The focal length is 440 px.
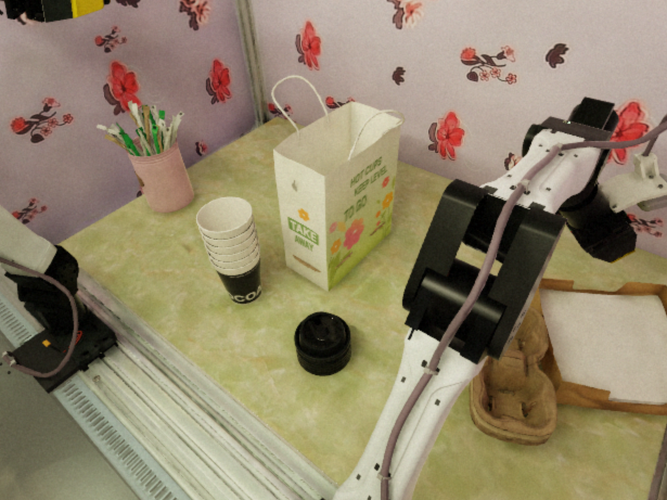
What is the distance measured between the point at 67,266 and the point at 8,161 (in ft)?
1.171

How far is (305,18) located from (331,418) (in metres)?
0.912

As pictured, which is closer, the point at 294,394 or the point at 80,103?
the point at 294,394

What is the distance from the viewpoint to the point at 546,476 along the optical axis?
585 millimetres

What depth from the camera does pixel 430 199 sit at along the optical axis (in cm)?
101.2

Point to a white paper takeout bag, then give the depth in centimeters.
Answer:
[329,179], 64.8 centimeters

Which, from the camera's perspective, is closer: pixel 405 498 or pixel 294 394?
pixel 405 498

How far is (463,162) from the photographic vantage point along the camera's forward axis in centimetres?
101.1

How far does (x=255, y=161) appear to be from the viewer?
116.0 centimetres

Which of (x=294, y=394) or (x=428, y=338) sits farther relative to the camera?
(x=294, y=394)

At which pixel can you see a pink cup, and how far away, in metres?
(172, 187), 0.977 metres

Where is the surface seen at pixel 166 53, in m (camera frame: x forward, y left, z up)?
(1.051, 0.402, 0.475)

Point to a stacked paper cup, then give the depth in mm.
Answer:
(222, 222), 750 mm

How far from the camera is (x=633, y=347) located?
2.234ft

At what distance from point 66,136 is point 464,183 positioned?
0.931 m

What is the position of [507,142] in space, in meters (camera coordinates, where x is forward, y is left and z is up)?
(0.918, -0.363, 0.225)

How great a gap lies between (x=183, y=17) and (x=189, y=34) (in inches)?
1.51

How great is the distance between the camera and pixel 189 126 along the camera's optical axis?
118.6 centimetres

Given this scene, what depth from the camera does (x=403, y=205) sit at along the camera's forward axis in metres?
0.999

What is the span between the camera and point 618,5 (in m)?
0.677
